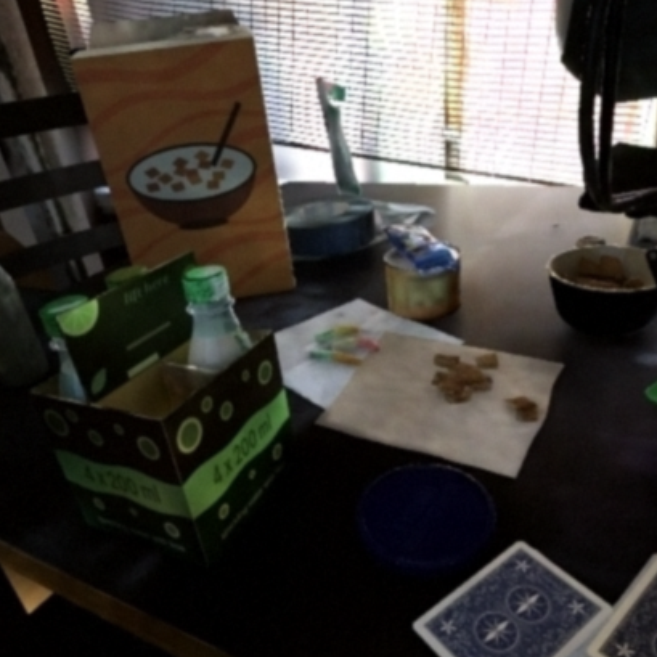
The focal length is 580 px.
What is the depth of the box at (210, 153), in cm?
64.8
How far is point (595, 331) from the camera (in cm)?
54.0
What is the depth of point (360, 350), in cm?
58.3
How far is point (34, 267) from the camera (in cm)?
118.1
